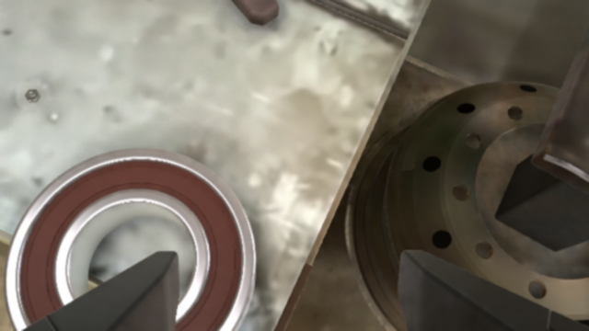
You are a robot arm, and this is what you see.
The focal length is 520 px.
Prompt: In a straight line, how far is the silver ball bearing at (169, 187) from the fingertips?
Response: about 13.0 cm

Prompt: Is the surface at (124, 132) within 4 cm of the gripper's line of approach?
Response: no

Prompt: What's the spacing between the jaw tips and the surface at (34, 243)?
Response: about 15.0 cm

